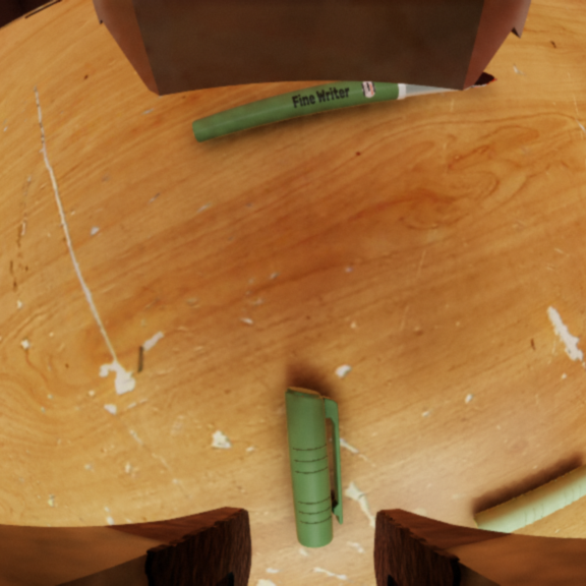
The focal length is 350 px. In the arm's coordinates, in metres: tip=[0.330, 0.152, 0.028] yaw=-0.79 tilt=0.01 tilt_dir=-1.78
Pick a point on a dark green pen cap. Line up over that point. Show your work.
Dark green pen cap: at (301, 406)
Where the gripper would land: (314, 487)
Gap right in the image ≈ -0.004 m
Gap up in the image ≈ 0.028 m
Image right, in the arm's axes = (cos(yaw), sin(yaw)) = (cos(-0.79), sin(-0.79)) = (0.704, -0.710)
Image up, in the arm's axes = (-sin(yaw), cos(yaw)) = (0.710, 0.704)
Move = gap right · image right + gap up · image up = -0.004 · (0.704, -0.710) + 0.028 · (0.710, 0.704) = (0.017, 0.023) m
New position = tip + move = (0.330, 0.152) + (0.017, 0.023) = (0.347, 0.175) m
Length of the move = √(0.017² + 0.023²) = 0.029 m
Lined up before moving (within 0.02 m)? 0.029 ≥ 0.02, so no
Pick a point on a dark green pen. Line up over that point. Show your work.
Dark green pen: at (328, 97)
Where the gripper would land: (314, 487)
Gap right in the image ≈ 0.004 m
Gap up in the image ≈ 0.134 m
Image right, in the arm's axes = (cos(yaw), sin(yaw)) = (cos(-0.79), sin(-0.79)) = (0.704, -0.710)
Image up, in the arm's axes = (-sin(yaw), cos(yaw)) = (0.710, 0.704)
Move = gap right · image right + gap up · image up = 0.004 · (0.704, -0.710) + 0.134 · (0.710, 0.704) = (0.098, 0.091) m
New position = tip + move = (0.330, 0.152) + (0.098, 0.091) = (0.428, 0.243) m
Length of the move = √(0.098² + 0.091²) = 0.134 m
Lined up before moving (within 0.02 m)? 0.134 ≥ 0.02, so no
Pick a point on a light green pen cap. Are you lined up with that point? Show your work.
Light green pen cap: at (560, 489)
Where the gripper would land: (314, 487)
Gap right in the image ≈ 0.096 m
Gap up in the image ≈ -0.015 m
Image right, in the arm's axes = (cos(yaw), sin(yaw)) = (cos(-0.79), sin(-0.79)) = (0.704, -0.710)
Image up, in the arm's axes = (-sin(yaw), cos(yaw)) = (0.710, 0.704)
Move = gap right · image right + gap up · image up = 0.096 · (0.704, -0.710) + (-0.015) · (0.710, 0.704) = (0.057, -0.079) m
New position = tip + move = (0.330, 0.152) + (0.057, -0.079) = (0.387, 0.073) m
Length of the move = √(0.057² + (-0.079)²) = 0.097 m
Lined up (within 0.02 m)? 0.097 ≥ 0.02, so no
